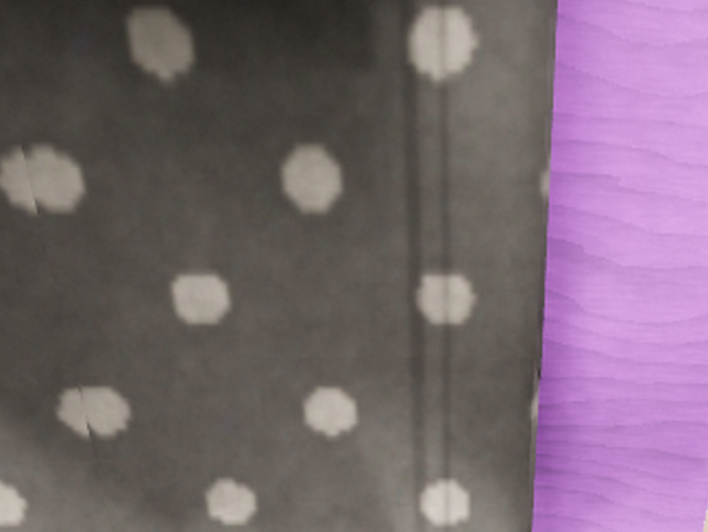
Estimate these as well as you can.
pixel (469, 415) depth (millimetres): 101
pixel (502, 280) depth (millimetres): 91
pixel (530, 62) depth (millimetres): 79
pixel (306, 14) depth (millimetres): 83
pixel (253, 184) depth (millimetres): 92
